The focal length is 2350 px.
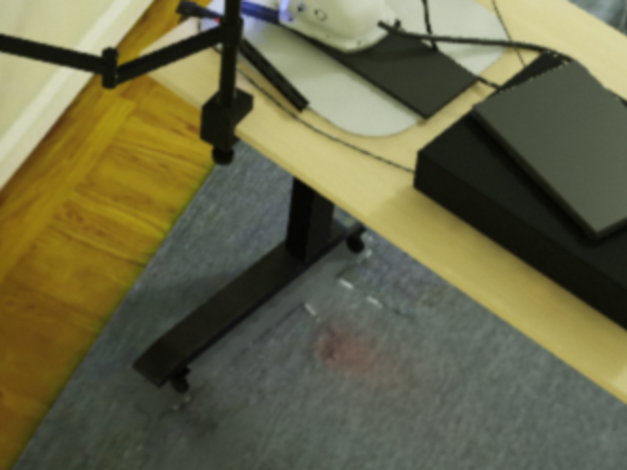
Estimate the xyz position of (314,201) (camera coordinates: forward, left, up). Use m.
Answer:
(4.810, -0.002, 0.070)

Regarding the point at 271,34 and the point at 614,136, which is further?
the point at 271,34

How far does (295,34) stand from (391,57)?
182mm

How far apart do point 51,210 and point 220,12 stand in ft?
3.31

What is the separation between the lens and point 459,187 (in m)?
3.91

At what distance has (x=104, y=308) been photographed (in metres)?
4.94

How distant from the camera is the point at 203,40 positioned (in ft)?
12.79

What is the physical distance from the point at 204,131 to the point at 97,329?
929 millimetres

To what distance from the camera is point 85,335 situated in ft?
16.02

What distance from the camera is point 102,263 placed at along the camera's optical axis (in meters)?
5.02

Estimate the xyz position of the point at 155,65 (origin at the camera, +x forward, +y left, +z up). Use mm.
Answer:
(3868, 260, 280)

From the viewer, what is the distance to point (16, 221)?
508.3 centimetres

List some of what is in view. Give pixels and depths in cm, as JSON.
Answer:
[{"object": "black rectangular slab", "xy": [552, 136], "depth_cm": 394.5}]

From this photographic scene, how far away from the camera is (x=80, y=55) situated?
150.23 inches

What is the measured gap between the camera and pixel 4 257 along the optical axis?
501.1 cm

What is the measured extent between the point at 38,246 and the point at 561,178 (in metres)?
1.53
